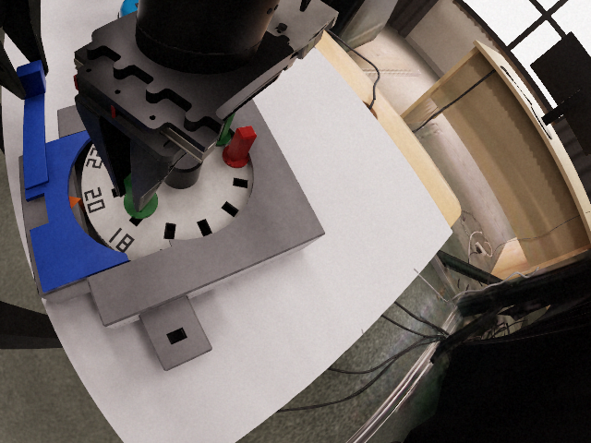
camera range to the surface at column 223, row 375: 21.9 cm
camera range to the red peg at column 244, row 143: 23.4 cm
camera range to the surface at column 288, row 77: 39.8 cm
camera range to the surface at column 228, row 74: 10.7 cm
